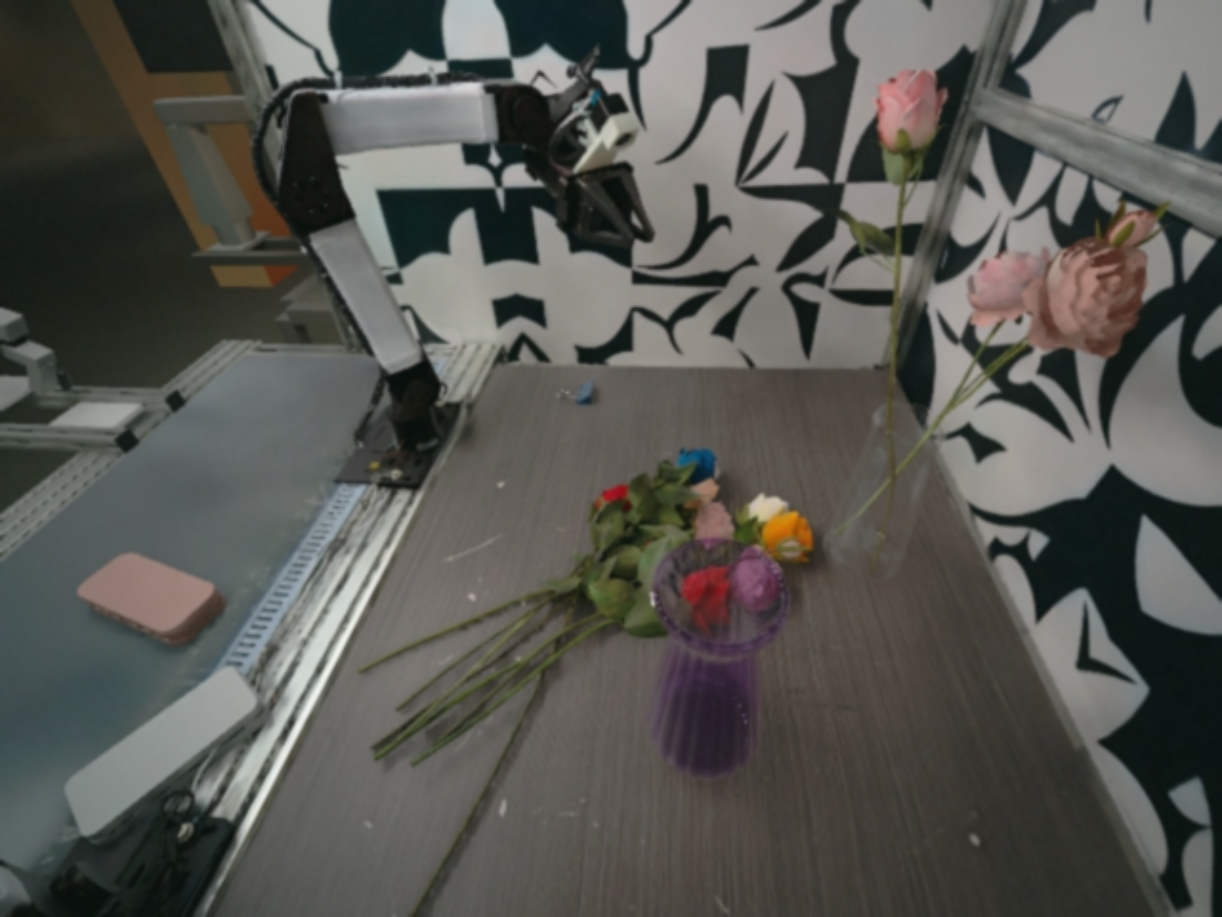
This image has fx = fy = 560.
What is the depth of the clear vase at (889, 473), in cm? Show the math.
True span: about 20.6 cm
Edges: (853, 576), (914, 403)
Apparent span = sqrt((914 - 853)^2 + (576 - 403)^2) = 183 px
Distance = focal length * true span / apparent span = 560 * 20.6 / 183 = 63.0 cm
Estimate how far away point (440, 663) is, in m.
0.59
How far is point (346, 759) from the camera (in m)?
0.52
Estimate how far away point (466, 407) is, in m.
0.94
